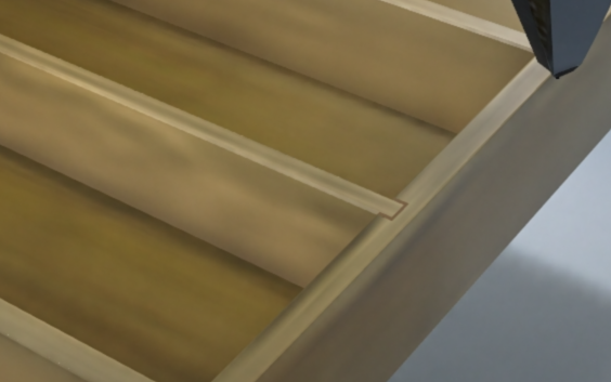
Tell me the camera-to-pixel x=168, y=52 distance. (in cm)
42.7 cm
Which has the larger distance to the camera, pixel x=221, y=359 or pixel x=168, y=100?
pixel x=168, y=100
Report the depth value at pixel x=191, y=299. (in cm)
35.1 cm
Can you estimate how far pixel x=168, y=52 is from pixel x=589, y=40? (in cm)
15.4 cm
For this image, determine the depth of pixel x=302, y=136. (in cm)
39.4 cm
